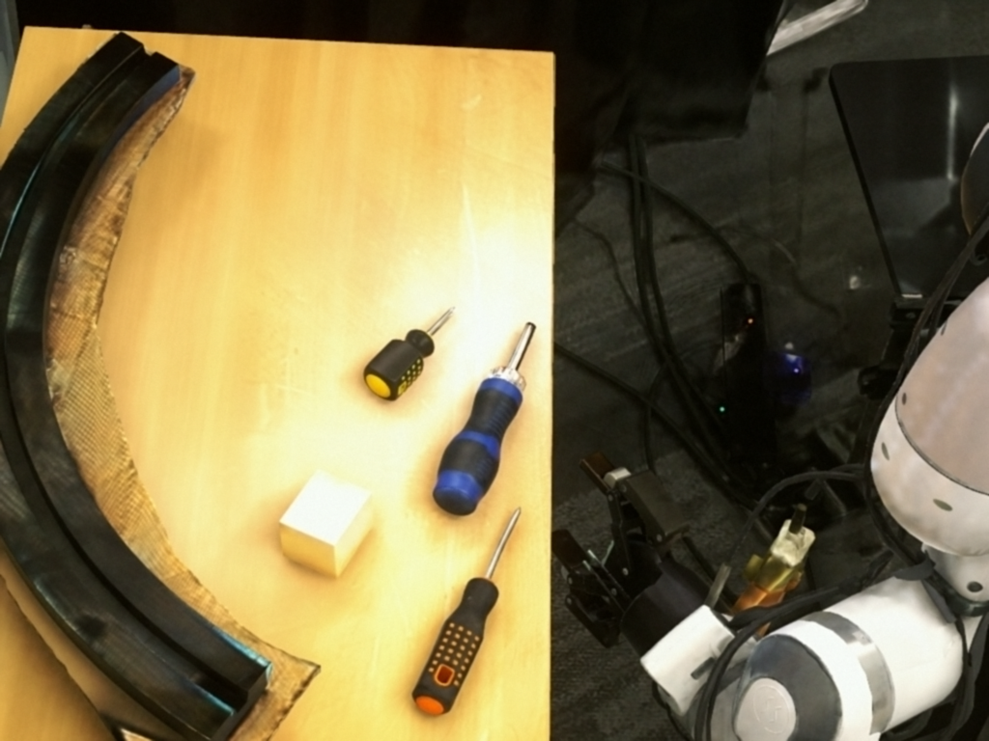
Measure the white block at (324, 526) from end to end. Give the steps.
Physical span ≈ 6.8 cm
Edges: (299, 563), (353, 484)
Span in the image = √((353 − 299)² + (563 − 484)²) = 96 px
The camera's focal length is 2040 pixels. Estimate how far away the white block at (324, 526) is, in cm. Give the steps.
Depth = focal length × physical span / span in the image = 2040 × 6.8 / 96 = 144.5 cm
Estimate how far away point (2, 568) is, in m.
1.346
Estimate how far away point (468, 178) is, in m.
1.666
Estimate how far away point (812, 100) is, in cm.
301.0
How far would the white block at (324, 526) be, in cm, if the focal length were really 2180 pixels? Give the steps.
Depth = focal length × physical span / span in the image = 2180 × 6.8 / 96 = 154.4 cm
